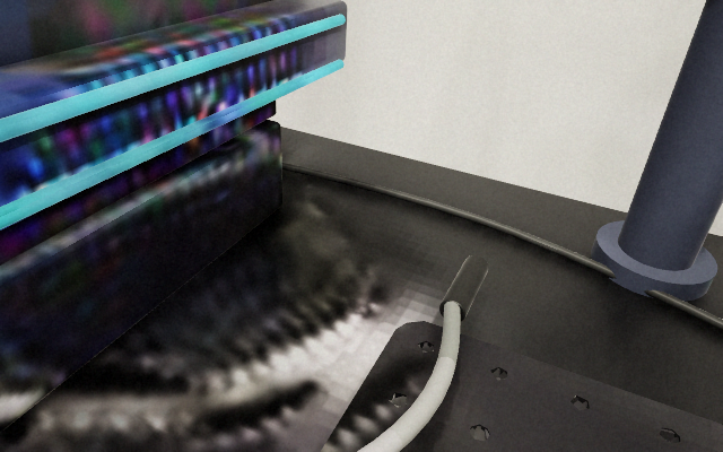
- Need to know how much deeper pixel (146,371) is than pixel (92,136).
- 26 mm
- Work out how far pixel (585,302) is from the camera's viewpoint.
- 232 mm
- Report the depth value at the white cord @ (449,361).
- 158 mm
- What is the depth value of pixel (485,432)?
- 158 mm
